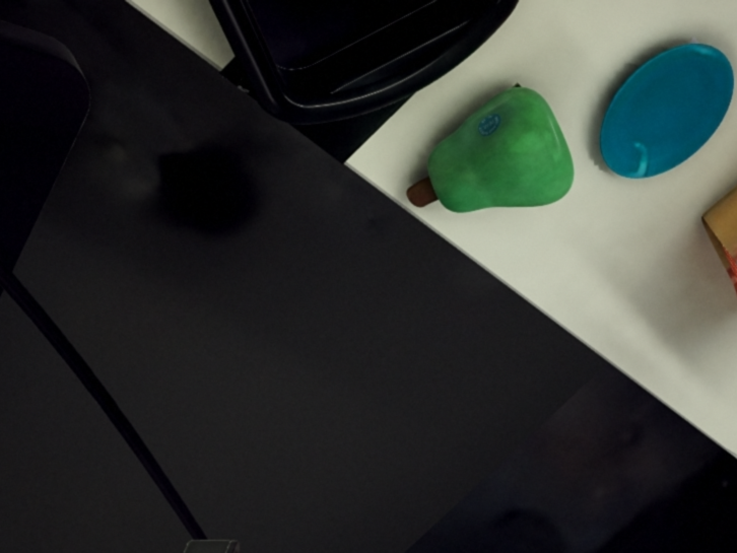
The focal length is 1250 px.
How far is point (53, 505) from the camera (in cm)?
190.6
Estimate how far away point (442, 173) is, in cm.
70.9
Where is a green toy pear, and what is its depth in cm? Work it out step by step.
Location: (509, 144)
Opposite edges: (429, 155), (567, 143)
Size in the image = √((567 − 429)² + (155 − 143)²) = 139 px
Actual size ≈ 7.9 cm
Depth = focal length × actual size ÷ size in the image = 1250 × 7.9 ÷ 139 = 71.0 cm
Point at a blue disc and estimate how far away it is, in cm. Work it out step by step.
Location: (646, 131)
Opposite edges: (609, 168), (723, 53)
Size in the image = √((723 − 609)² + (168 − 53)²) = 162 px
Actual size ≈ 9.9 cm
Depth = focal length × actual size ÷ size in the image = 1250 × 9.9 ÷ 162 = 76.4 cm
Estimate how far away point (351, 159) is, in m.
0.707
